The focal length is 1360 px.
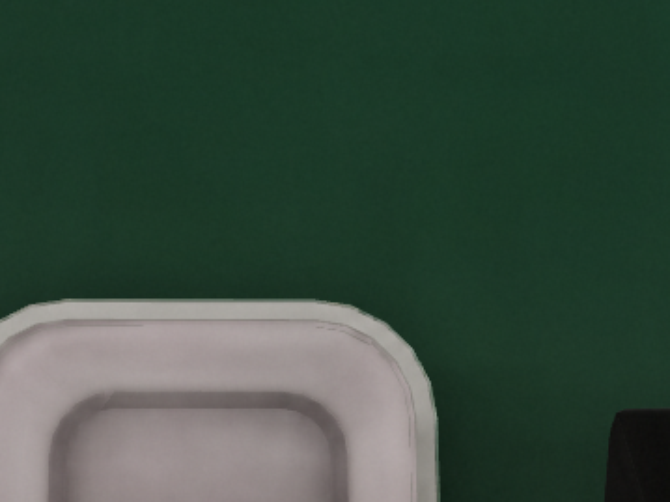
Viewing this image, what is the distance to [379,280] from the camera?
12.5cm

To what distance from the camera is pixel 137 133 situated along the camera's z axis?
0.126 meters

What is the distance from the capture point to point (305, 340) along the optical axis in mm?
87

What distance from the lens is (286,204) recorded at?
4.96 inches

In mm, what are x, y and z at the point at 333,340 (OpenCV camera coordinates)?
(0, 6, 86)

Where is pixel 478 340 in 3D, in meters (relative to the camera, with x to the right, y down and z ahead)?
(0.013, 0.008, 0.125)

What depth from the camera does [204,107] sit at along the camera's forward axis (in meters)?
0.127

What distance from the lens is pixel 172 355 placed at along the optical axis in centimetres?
9.4

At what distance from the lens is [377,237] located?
12.6 centimetres

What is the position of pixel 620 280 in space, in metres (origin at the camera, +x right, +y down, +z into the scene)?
(0.026, 0.003, 0.127)

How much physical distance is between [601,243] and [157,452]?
45 mm

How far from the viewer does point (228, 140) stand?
0.127 m

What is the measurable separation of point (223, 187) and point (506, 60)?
30mm

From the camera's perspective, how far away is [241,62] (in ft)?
0.421
